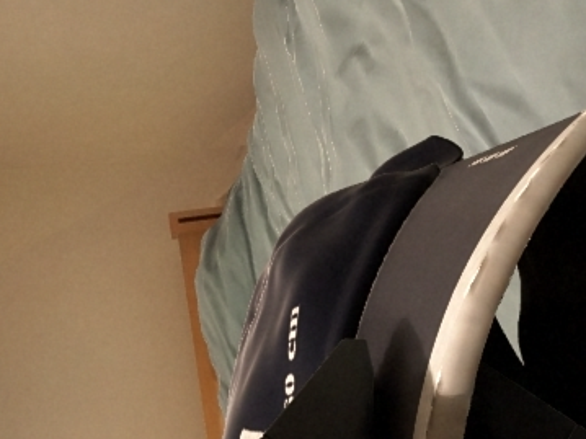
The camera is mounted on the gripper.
Find how much deeper the point at (102,48) is than the point at (395,413) in this image. No need to be exact. 169cm
Which of the two, the point at (71,33) or the point at (319,354), is further from the camera? the point at (71,33)
depth from camera for the point at (469,62)
No need to be exact. 43cm
